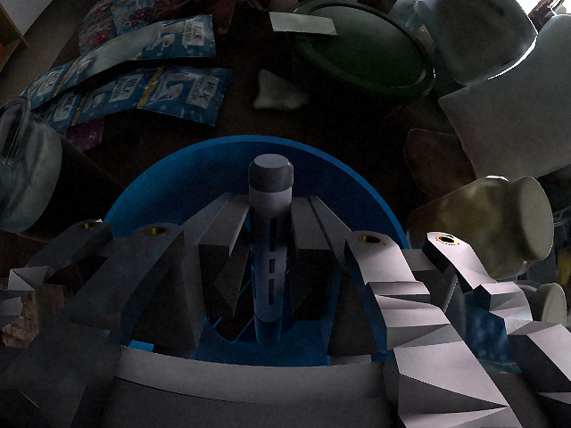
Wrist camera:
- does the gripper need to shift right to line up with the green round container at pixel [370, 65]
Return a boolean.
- True
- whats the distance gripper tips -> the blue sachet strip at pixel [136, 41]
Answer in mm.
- Approx. 279 millimetres
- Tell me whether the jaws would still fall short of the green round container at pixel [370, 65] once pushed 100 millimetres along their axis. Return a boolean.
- True
